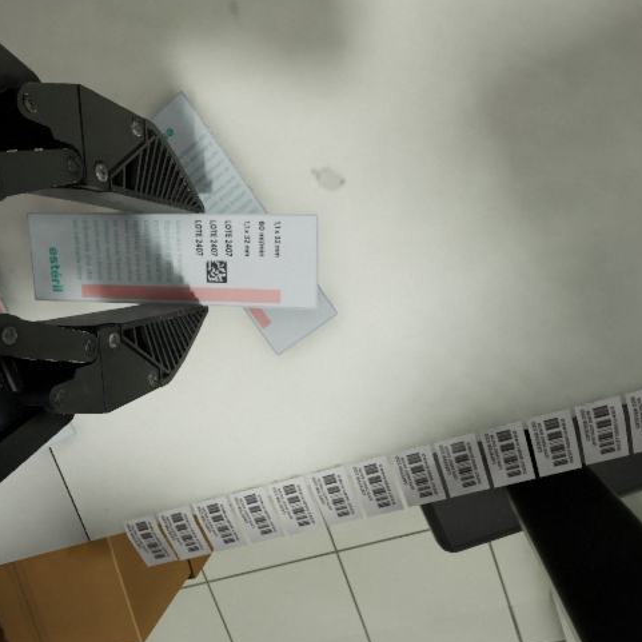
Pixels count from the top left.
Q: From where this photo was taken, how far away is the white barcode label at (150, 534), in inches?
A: 10.1 inches
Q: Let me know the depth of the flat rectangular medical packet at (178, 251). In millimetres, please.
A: 190 millimetres
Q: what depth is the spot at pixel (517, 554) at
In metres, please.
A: 1.329 metres
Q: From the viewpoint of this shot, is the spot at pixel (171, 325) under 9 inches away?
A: Yes
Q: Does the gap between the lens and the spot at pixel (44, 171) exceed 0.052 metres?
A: Yes
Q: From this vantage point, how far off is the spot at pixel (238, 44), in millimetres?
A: 219 millimetres
